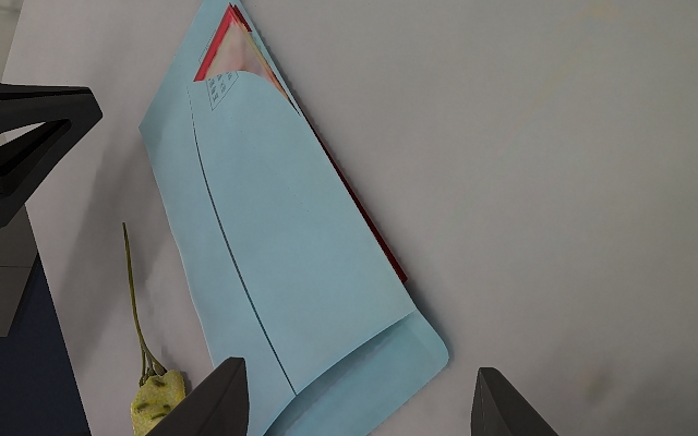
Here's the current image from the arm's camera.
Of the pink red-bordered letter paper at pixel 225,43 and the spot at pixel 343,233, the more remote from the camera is the pink red-bordered letter paper at pixel 225,43.
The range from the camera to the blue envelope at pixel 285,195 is 24.6 centimetres.
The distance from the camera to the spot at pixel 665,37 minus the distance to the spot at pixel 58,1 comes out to -34.9 centimetres.
